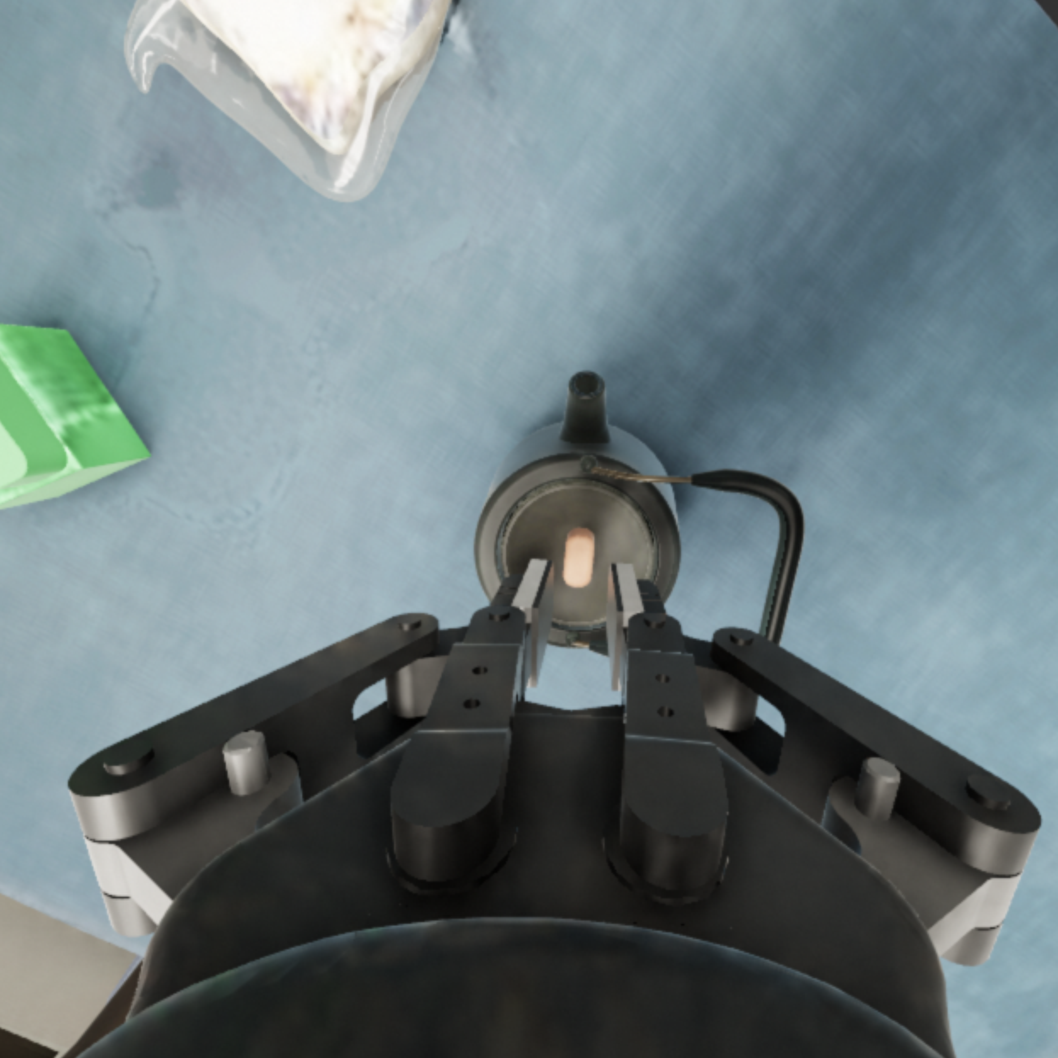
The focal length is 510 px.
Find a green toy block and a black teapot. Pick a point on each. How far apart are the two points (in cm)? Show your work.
Green toy block: pixel (16, 418), depth ≈ 19.7 cm
Black teapot: pixel (590, 455), depth ≈ 17.9 cm
Difference across the image ≈ 22.3 cm
Depth difference = 19.7 - 17.9 = 1.8 cm
Straight-line distance = √(difference across the image² + depth difference²) = √(22.3² + 1.8²) = 22.4 cm
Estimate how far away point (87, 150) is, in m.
0.210
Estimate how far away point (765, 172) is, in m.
0.213
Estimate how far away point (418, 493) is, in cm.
25.3
